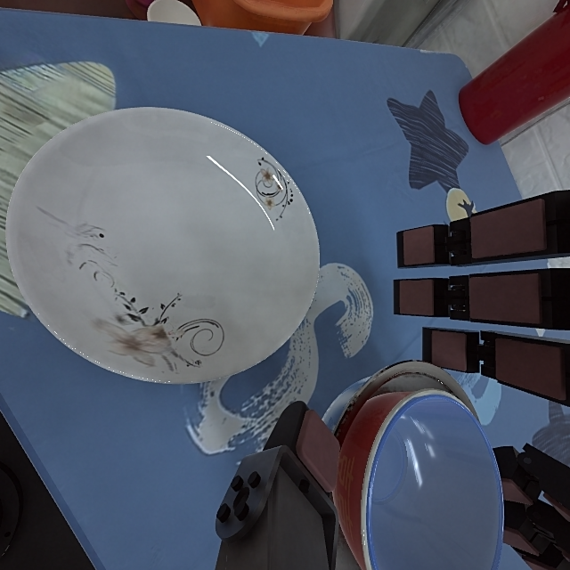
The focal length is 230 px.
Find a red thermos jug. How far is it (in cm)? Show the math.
Pixel: (541, 52)
Edges: (506, 51), (555, 105)
Span in the image = √((555 - 506)² + (105 - 51)²) = 73 px
Real span ≈ 12.2 cm
Distance = focal length × real span / span in the image = 230 × 12.2 / 73 = 38.4 cm
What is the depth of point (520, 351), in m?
0.12
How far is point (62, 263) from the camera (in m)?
0.12
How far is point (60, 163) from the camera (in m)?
0.12
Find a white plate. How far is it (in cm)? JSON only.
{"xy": [196, 239], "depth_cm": 16.8}
